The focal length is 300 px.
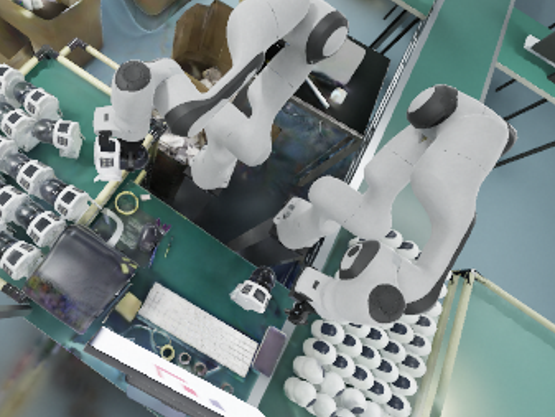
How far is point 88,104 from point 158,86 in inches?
27.56

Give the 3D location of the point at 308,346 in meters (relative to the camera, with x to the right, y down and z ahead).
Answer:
(0.076, 0.489, 1.188)

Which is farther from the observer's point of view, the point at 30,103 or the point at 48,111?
the point at 48,111

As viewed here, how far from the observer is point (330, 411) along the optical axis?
1.076m

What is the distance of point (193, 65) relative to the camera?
80.63 inches

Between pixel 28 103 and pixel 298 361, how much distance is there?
4.252ft

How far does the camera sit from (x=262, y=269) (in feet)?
3.553

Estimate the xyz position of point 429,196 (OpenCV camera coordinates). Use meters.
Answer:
(0.276, -0.027, 0.750)

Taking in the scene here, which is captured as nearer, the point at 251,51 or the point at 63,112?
the point at 251,51

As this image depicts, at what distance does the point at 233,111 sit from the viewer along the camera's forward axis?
0.898 meters

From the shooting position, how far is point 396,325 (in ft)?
4.322

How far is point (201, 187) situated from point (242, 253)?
0.517 metres

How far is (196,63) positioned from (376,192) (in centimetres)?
169.5

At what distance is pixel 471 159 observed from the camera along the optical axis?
723mm

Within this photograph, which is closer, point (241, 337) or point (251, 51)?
point (251, 51)

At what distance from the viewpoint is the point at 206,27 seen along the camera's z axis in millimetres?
1983

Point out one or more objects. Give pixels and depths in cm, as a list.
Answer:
- white keyboard [205, 325]: 104.6 cm
- computer monitor [165, 389]: 60.4 cm

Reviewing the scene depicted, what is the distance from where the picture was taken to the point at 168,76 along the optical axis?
583mm
